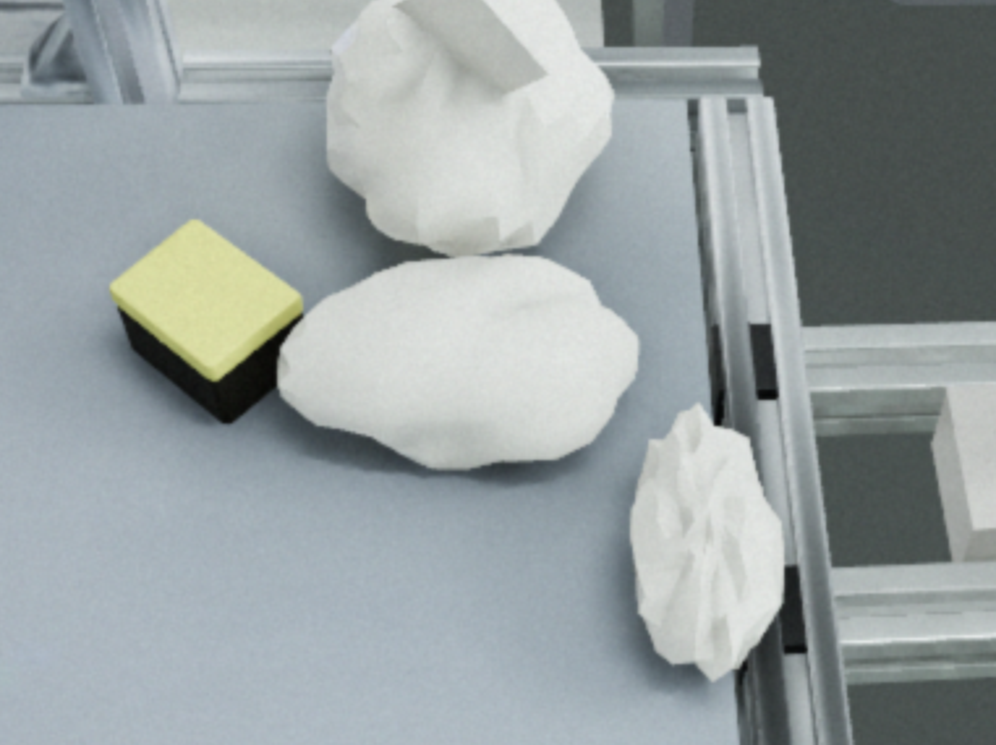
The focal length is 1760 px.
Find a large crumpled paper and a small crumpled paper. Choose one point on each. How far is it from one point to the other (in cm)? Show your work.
Large crumpled paper: at (479, 152), depth ~ 59.0 cm
Small crumpled paper: at (712, 524), depth ~ 53.9 cm
Gap across the image ~ 14.5 cm
Depth gap = 59.0 - 53.9 = 5.1 cm
Total distance = sqrt(gap across the image**2 + depth gap**2) = sqrt(14.5**2 + 5.1**2) = 15.4 cm
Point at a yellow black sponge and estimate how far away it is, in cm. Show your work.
Position in the image: (189, 291)
Edge pixels: (162, 373), (254, 261)
Size in the image = sqrt((254 - 162)**2 + (373 - 261)**2) = 145 px
True size ~ 5.1 cm
Distance from the camera = focal length * true size / size in the image = 1760 * 5.1 / 145 = 61.9 cm
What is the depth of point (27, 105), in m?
0.674
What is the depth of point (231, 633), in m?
0.554
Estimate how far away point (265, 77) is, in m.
0.701
